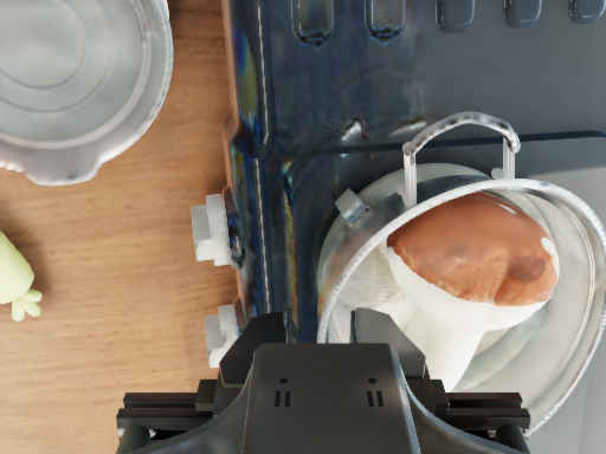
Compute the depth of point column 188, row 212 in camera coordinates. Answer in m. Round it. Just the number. 0.27
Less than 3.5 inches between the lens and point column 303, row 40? No
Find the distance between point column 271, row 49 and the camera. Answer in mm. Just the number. 205
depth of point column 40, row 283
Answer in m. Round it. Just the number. 0.27
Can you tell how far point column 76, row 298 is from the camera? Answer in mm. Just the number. 274
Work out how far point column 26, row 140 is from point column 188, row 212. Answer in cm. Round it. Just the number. 10
